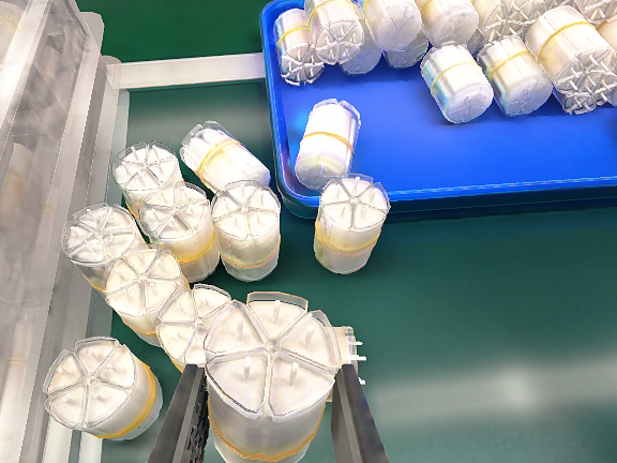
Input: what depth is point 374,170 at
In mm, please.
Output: It's roughly 323 millimetres from the lens.
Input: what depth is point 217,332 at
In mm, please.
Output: It's roughly 123 millimetres from the lens.
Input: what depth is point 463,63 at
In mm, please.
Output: It's roughly 337 millimetres from the lens.
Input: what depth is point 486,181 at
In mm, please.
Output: It's roughly 324 millimetres from the lens.
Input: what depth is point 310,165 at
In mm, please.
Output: It's roughly 285 millimetres from the lens.
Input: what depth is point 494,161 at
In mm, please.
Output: It's roughly 336 millimetres from the lens.
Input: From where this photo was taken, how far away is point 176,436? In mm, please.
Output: Depth: 102 millimetres.
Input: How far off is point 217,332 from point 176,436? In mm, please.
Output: About 31 millimetres.
